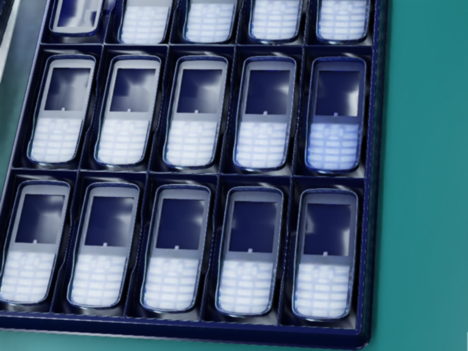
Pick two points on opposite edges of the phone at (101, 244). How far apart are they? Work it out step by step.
Physical size ≈ 5.4 cm
Endpoints: (75, 240), (132, 250)
Size in the image = √((132 - 75)² + (250 - 240)²) = 58 px
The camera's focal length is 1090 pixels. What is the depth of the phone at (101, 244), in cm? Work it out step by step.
Depth = focal length · physical size / size in the image = 1090 · 5.4 / 58 = 101.5 cm
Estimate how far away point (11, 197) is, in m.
1.006
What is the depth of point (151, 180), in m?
0.990
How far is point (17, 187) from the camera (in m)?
1.012
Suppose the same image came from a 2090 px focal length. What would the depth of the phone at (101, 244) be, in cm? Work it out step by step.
Depth = focal length · physical size / size in the image = 2090 · 5.4 / 58 = 194.6 cm
